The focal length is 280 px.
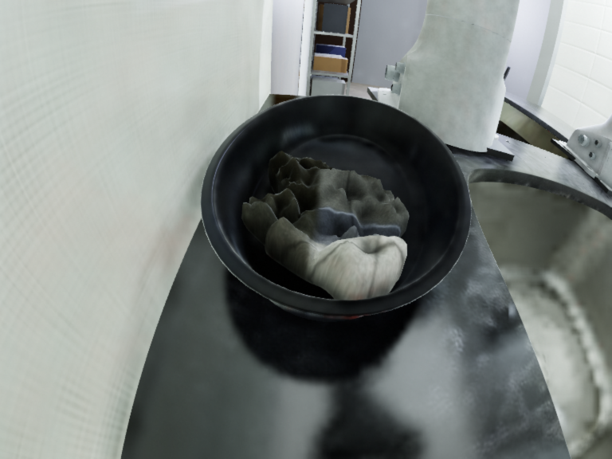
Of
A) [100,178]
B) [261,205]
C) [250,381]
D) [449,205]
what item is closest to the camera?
[100,178]

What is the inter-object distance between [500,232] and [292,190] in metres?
0.37

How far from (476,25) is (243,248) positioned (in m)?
0.31

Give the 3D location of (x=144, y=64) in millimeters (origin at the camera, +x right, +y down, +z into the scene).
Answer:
(-59, -60, 76)

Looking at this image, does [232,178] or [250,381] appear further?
[232,178]

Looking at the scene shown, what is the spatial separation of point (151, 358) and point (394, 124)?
0.849 ft

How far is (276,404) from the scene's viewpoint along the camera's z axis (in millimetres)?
87

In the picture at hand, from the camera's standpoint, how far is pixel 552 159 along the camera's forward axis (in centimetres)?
33.9

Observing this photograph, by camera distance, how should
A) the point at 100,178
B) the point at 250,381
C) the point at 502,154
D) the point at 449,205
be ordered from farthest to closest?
the point at 502,154 > the point at 449,205 > the point at 250,381 > the point at 100,178

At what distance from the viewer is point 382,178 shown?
204 mm

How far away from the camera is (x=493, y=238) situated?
0.36m

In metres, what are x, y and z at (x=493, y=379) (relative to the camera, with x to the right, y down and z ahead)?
(0.086, 0.069, 0.092)

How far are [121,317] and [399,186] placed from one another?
0.19m

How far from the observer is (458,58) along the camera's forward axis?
0.22 meters

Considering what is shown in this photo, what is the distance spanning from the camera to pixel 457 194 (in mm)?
137

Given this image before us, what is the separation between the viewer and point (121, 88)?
2.63 inches

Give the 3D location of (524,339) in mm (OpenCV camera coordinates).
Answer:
(117, 59, 106)

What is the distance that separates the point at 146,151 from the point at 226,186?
0.05 metres

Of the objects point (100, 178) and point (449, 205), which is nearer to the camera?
point (100, 178)

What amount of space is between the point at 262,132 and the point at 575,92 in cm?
174.1

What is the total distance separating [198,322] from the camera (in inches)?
4.30

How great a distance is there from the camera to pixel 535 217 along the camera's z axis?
0.33 meters

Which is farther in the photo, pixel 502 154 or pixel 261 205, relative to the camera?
pixel 502 154
